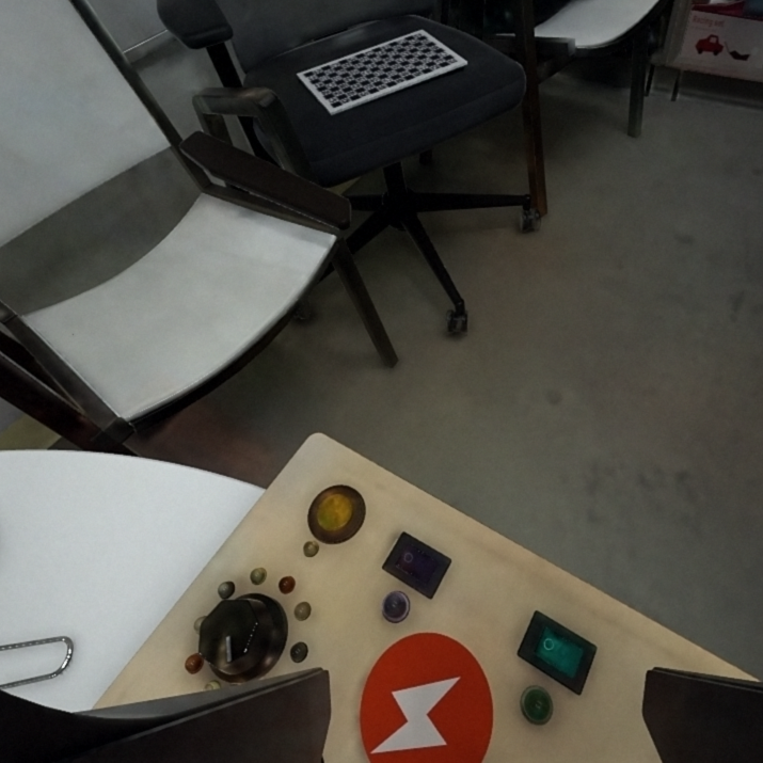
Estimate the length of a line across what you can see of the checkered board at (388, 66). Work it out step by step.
Physical span: about 29.2 cm
Endpoints: (313, 94), (446, 46)
Span in the image = sqrt((446 - 313)^2 + (94 - 46)^2) = 141 px
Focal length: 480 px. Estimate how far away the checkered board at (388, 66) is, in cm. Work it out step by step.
Depth = focal length * physical span / span in the image = 480 * 29.2 / 141 = 99.4 cm
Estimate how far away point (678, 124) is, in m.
1.637
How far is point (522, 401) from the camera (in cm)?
107.7
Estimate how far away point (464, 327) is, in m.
1.169
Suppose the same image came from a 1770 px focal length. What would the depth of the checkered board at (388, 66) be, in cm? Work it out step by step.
Depth = focal length * physical span / span in the image = 1770 * 29.2 / 141 = 366.6 cm
